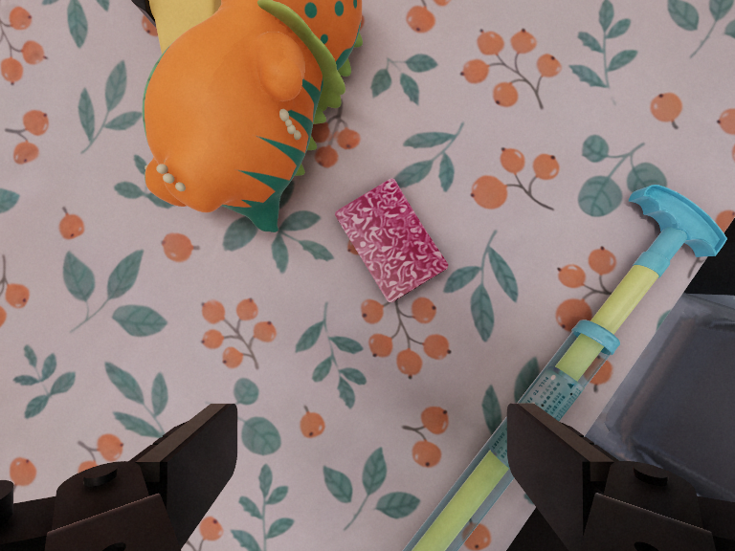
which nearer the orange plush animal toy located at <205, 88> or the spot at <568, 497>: the spot at <568, 497>
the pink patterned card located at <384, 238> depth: 27.6 cm
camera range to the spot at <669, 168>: 27.4 cm
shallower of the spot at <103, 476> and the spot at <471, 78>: the spot at <103, 476>
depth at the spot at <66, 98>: 29.8 cm
